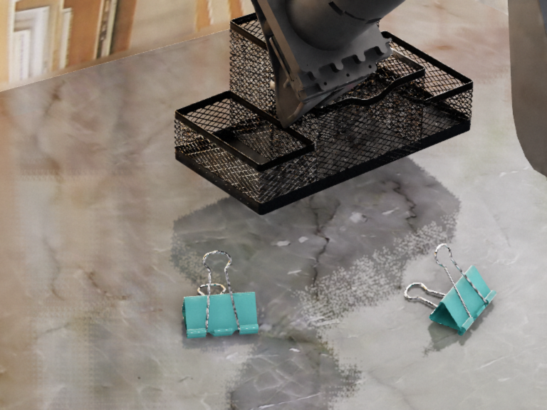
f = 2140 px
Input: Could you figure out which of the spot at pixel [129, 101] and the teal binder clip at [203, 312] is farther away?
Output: the spot at pixel [129, 101]
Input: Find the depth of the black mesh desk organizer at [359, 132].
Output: 154 cm
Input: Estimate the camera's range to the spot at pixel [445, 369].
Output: 145 cm
